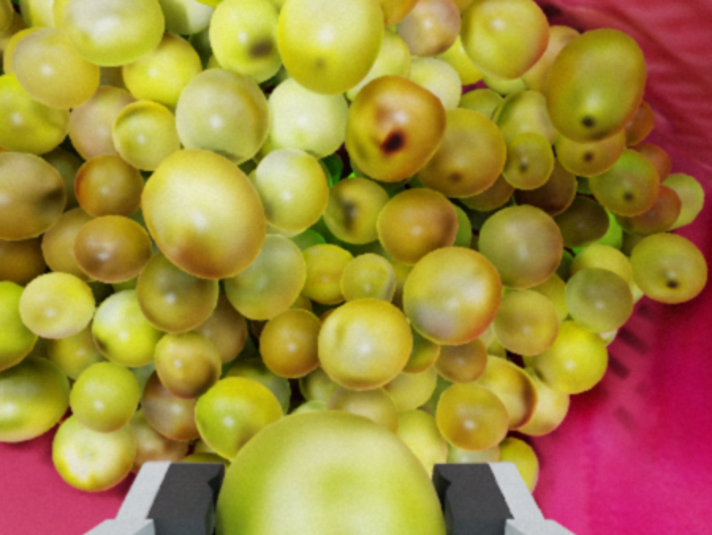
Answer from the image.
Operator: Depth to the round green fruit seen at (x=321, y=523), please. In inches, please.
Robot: The camera sees the round green fruit seen at (x=321, y=523) at a depth of 3.1 in.
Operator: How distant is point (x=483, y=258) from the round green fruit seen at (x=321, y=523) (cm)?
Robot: Taking depth into account, the round green fruit seen at (x=321, y=523) and point (x=483, y=258) are 17.7 cm apart.
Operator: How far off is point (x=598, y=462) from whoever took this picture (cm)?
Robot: In this image, the depth of point (x=598, y=462) is roughly 31.6 cm.
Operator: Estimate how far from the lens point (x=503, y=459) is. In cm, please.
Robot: The estimated depth of point (x=503, y=459) from the camera is 31.5 cm.
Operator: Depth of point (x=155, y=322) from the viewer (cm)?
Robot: From the lens, point (x=155, y=322) is about 22.6 cm away.
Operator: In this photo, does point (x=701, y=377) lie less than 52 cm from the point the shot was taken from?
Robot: yes
